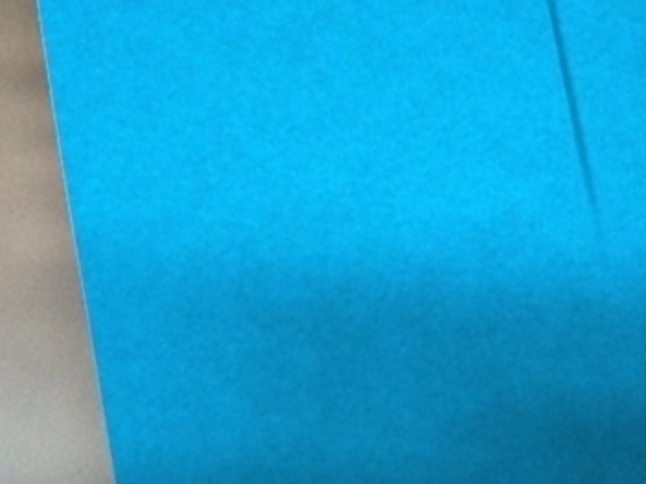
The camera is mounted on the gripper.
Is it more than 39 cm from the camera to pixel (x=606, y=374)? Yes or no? no
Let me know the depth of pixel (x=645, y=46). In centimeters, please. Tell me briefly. Measured from the camera, pixel (x=645, y=46) is 18.7 cm away.
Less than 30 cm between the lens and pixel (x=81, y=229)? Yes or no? yes
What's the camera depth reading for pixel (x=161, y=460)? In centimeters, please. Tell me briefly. From where the picture was taken, pixel (x=161, y=460) is about 17.2 cm away.
